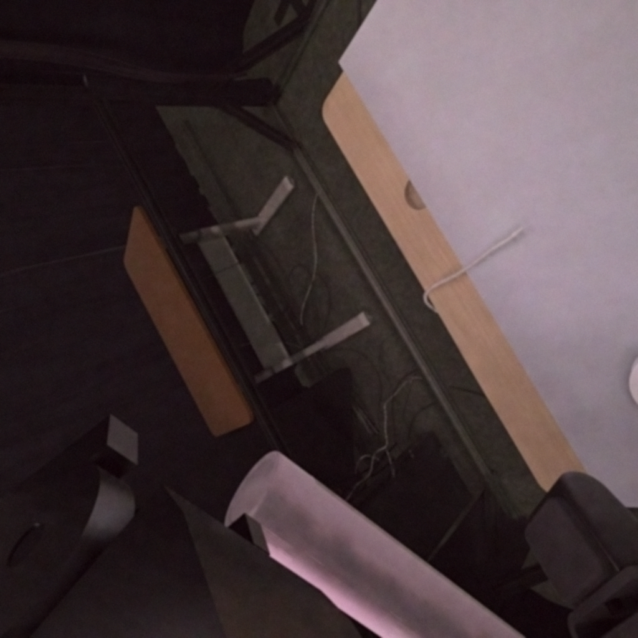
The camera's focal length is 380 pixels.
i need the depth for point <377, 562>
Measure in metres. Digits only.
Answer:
0.106
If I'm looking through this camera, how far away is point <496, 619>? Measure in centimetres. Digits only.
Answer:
12.5
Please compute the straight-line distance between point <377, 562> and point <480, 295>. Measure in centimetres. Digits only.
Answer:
56.0
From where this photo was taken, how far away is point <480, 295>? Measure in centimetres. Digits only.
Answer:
60.0
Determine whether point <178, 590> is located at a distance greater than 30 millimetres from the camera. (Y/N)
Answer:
N
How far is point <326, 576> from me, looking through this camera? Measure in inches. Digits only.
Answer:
4.0
